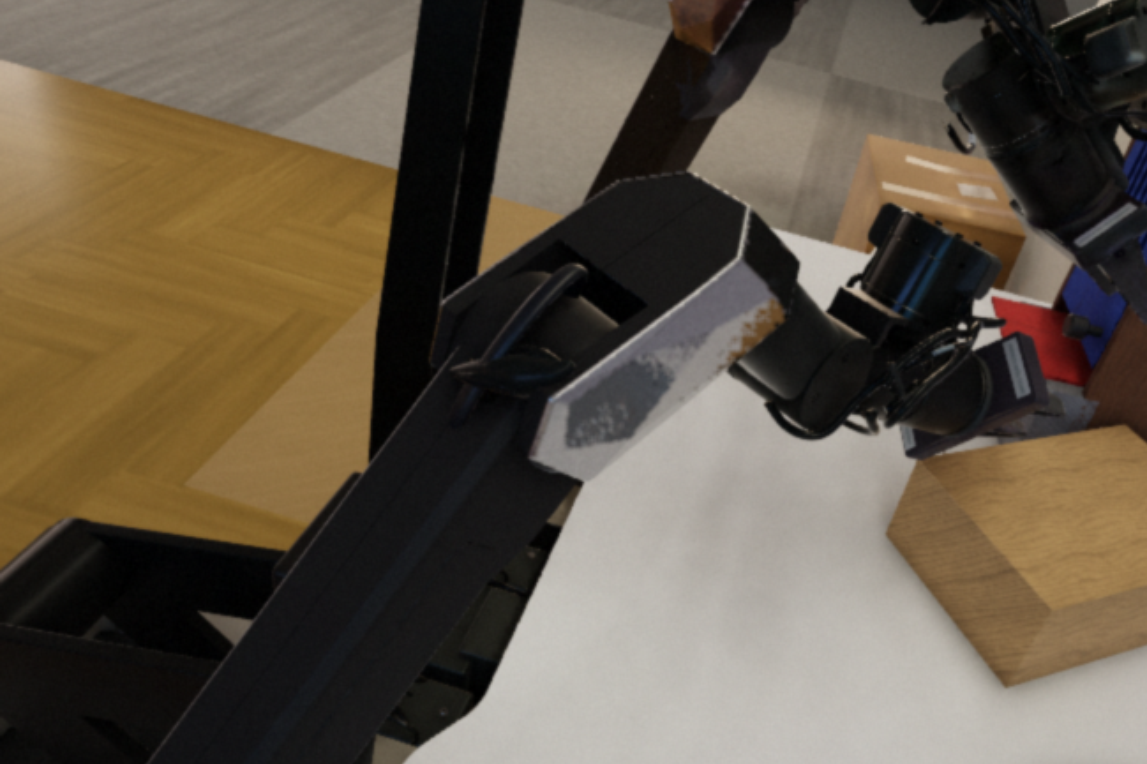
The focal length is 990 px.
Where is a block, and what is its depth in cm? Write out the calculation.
Position in the image: (1052, 512)
Edges: (1046, 437), (1113, 655)
Size in the image = √((1113 - 1046)² + (655 - 437)²) = 228 px
Real size ≈ 16.9 cm
Distance = focal length × real size / size in the image = 990 × 16.9 / 228 = 73.4 cm
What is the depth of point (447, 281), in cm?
62.6
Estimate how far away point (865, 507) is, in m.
0.800
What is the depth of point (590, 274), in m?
0.410
